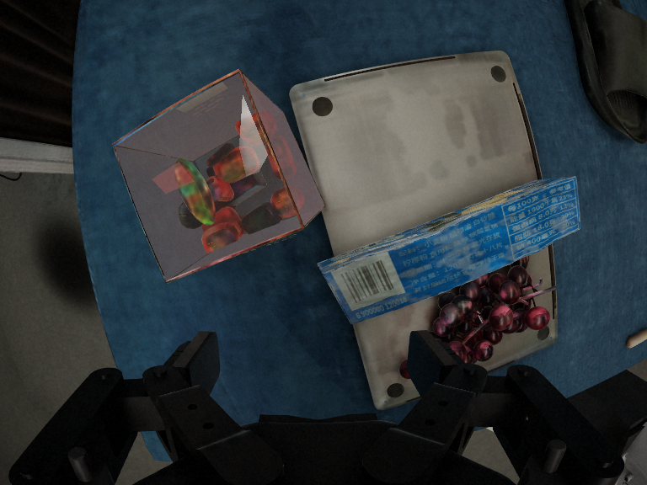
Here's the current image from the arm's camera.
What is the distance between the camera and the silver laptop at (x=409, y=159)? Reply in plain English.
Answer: The camera is 25.5 cm from the silver laptop at (x=409, y=159).
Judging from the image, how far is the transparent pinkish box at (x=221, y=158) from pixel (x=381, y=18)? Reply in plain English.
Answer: About 21.3 cm, straight-line.
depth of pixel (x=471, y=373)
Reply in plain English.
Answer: 9.5 cm.
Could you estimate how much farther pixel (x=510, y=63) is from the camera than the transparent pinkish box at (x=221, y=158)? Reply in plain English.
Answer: Looks like 9.8 cm.
